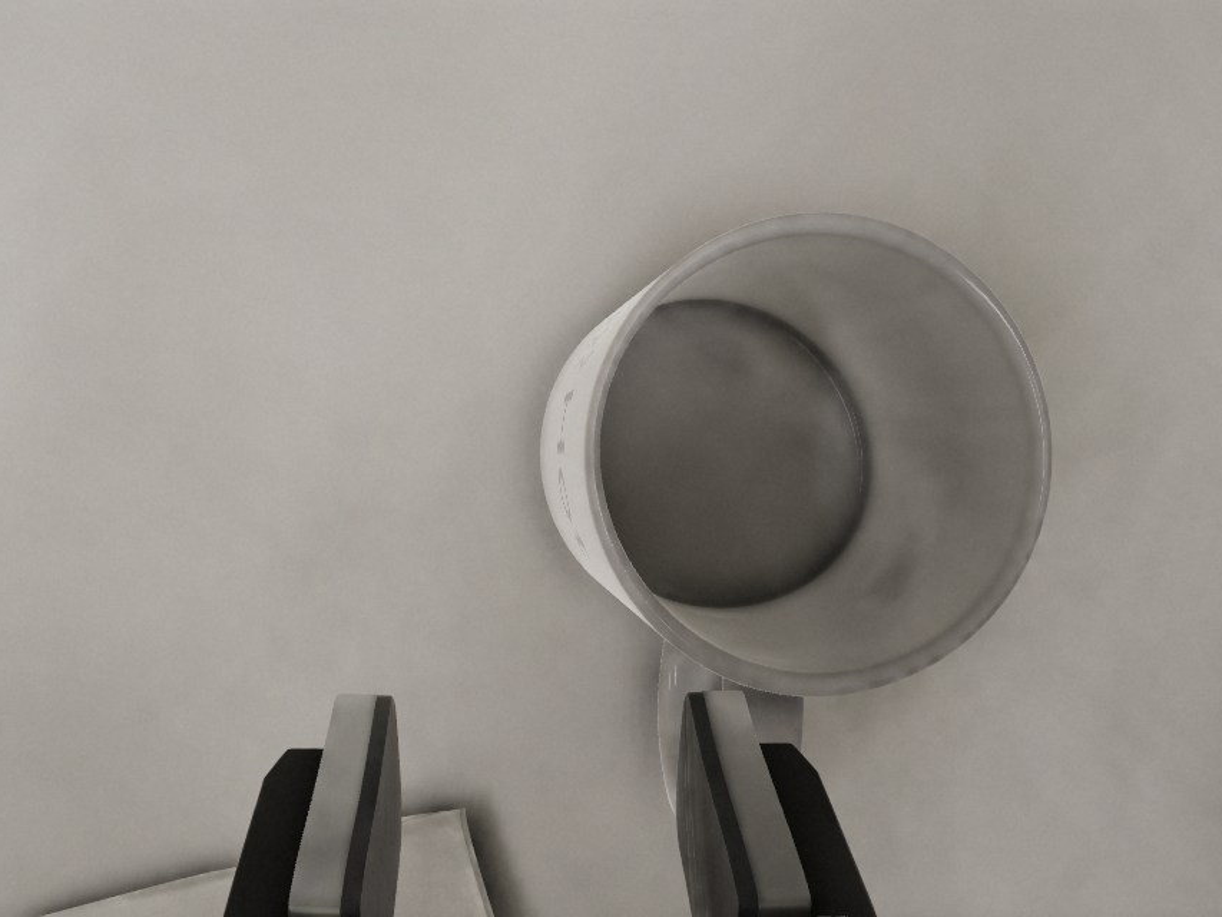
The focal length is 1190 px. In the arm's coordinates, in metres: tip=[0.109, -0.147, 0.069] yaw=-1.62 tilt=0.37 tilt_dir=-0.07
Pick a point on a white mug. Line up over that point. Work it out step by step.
White mug: at (800, 509)
Spot straight below the gripper: (513, 584)
Error right in the image ≈ 0.069 m
Error up in the image ≈ 0.019 m
Image right, in the arm's axes = (cos(yaw), sin(yaw)) = (cos(-1.62), sin(-1.62)) = (-0.049, -0.999)
Image up, in the arm's axes = (-sin(yaw), cos(yaw)) = (0.999, -0.049)
Move = error right * image right + error up * image up = 0.069 * (-0.049, -0.999) + 0.019 * (0.999, -0.049) = (0.016, -0.070) m
New position = tip + move = (0.109, -0.147) + (0.016, -0.070) = (0.125, -0.217) m
Distance to move = sqrt(0.016^2 + (-0.070)^2) = 0.072 m
Lined up already (within 0.02 m)? 0.072 >= 0.02, so no
